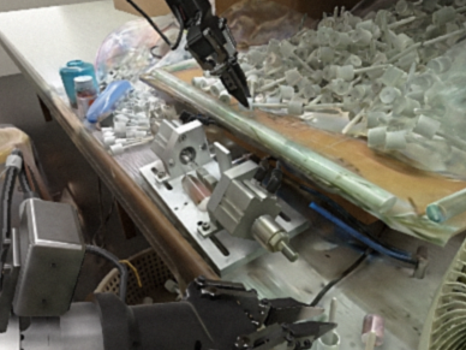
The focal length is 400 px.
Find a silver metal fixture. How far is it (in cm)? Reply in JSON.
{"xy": [223, 194], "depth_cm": 47.6}
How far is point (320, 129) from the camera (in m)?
0.549
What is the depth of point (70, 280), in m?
0.181
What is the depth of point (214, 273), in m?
0.467
